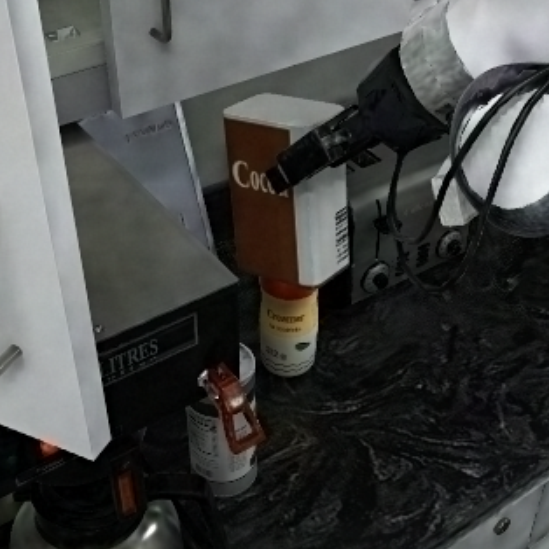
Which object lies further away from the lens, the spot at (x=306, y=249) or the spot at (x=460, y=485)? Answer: spot at (x=460, y=485)
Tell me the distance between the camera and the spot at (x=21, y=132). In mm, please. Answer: 423
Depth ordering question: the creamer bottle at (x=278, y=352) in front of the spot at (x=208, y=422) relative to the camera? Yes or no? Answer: No.
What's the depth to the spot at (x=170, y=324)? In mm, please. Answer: 689
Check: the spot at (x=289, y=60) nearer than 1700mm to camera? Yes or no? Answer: Yes.
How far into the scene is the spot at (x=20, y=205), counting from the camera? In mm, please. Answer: 454
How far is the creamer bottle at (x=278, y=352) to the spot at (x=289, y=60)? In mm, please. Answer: 414
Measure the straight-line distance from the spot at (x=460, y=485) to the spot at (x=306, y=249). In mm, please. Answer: 448
